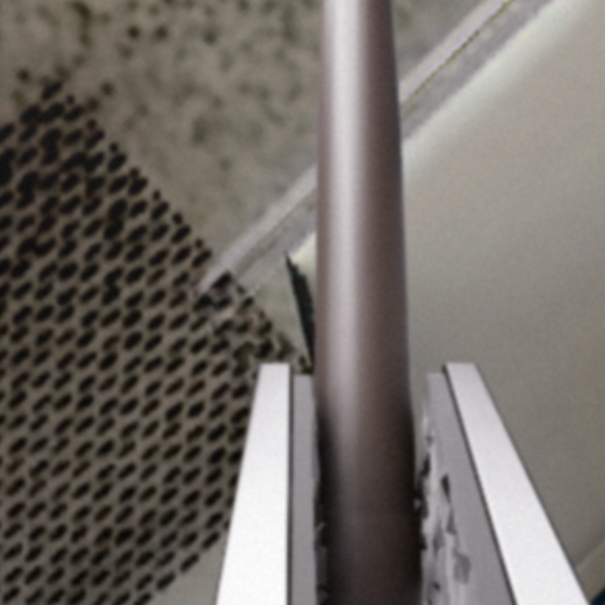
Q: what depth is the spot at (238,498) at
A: 3.5 inches
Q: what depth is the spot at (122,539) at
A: 11.1 inches
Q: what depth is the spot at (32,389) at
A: 11.0 inches
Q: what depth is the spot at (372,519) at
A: 4.3 inches
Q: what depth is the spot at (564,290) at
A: 11.3 inches
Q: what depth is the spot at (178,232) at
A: 11.1 inches
